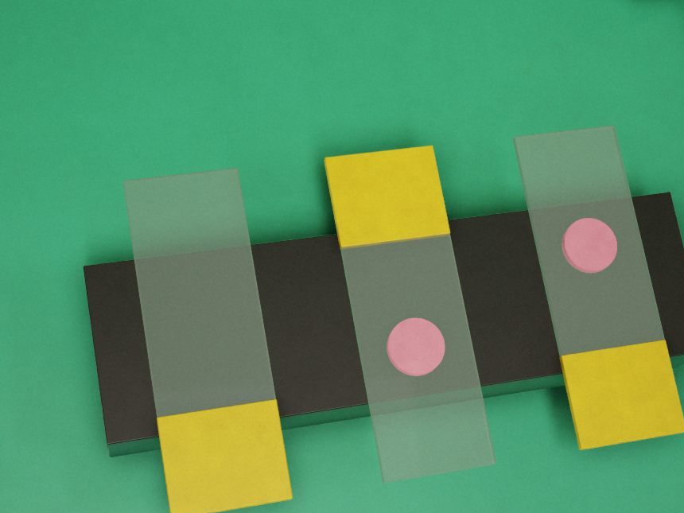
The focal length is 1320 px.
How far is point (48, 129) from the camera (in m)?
0.318
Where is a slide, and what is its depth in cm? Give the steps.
Position in the image: (430, 378)
Edge pixels: (380, 151), (439, 473)
Size in the image = √((439 - 380)² + (473 - 151)²) = 327 px
Physical size ≈ 7.6 cm
Depth = focal length × physical size / size in the image = 1320 × 7.6 / 327 = 30.7 cm
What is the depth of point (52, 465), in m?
0.298
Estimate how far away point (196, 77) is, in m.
0.328
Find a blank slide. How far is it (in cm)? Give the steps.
Position in the image: (208, 251)
Edge pixels: (184, 173), (232, 509)
Size in the image = √((232 - 184)² + (509 - 173)²) = 339 px
Physical size ≈ 7.6 cm
Depth = focal length × physical size / size in the image = 1320 × 7.6 / 339 = 29.6 cm
